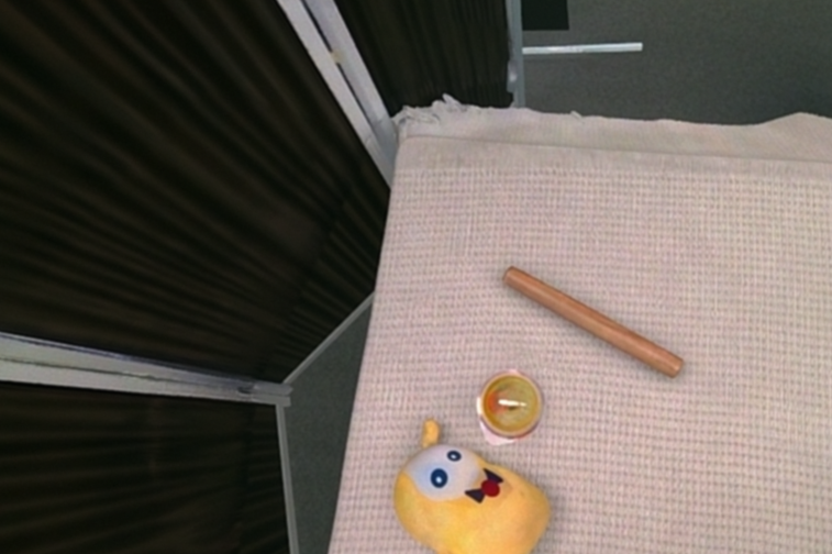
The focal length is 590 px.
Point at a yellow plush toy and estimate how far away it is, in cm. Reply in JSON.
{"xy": [483, 500], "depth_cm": 59.9}
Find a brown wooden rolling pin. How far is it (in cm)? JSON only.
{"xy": [638, 344], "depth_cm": 70.6}
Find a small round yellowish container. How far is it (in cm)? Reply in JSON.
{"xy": [510, 408], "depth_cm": 66.5}
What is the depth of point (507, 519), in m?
0.592
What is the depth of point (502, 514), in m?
0.592
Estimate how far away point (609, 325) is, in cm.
71.5
